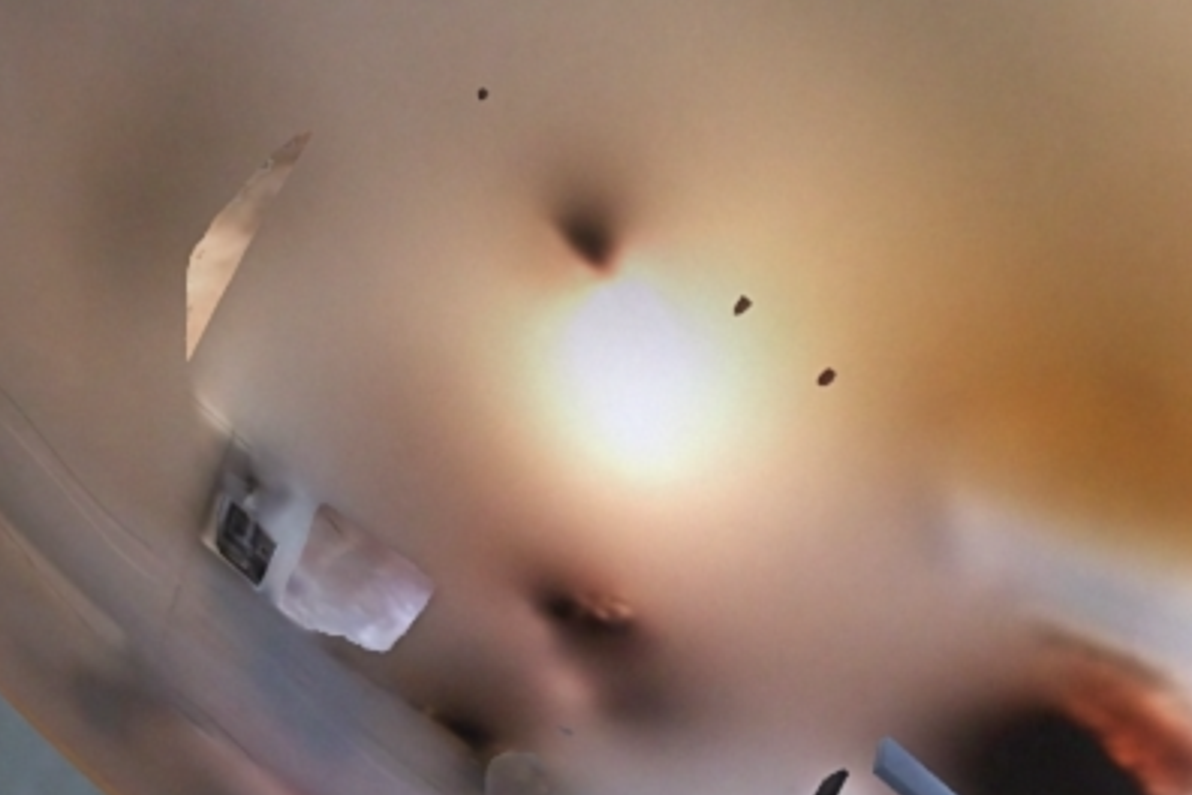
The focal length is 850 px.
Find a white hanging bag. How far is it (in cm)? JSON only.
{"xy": [389, 591], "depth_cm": 87.6}
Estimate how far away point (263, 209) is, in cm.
68.7
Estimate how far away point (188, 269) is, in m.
0.76
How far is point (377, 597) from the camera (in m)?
0.89
